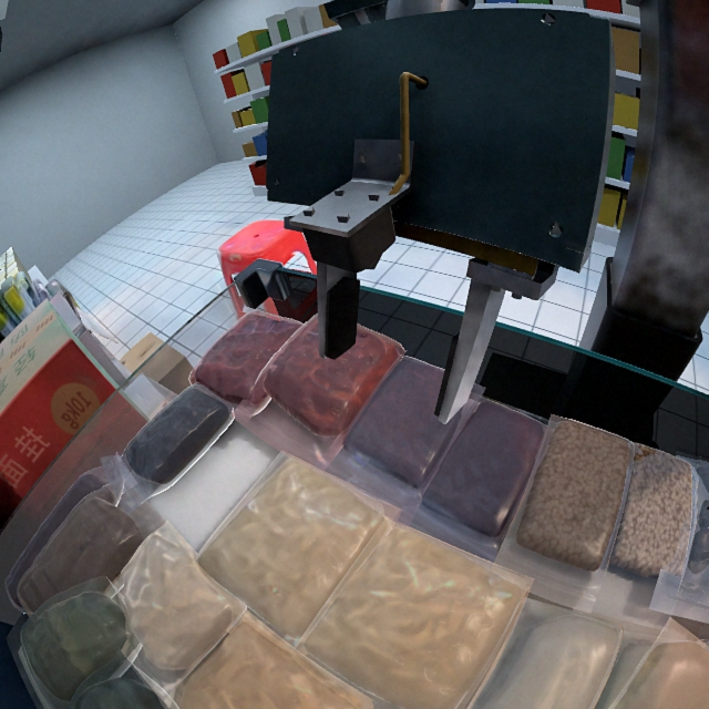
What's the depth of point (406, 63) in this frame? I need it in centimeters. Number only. 9.3
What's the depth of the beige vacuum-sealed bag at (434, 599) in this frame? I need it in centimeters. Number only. 16.9
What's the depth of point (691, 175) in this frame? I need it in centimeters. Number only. 18.0
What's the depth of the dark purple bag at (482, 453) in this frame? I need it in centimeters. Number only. 25.2
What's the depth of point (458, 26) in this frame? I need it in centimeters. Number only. 7.5
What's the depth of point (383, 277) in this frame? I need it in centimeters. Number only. 183.7
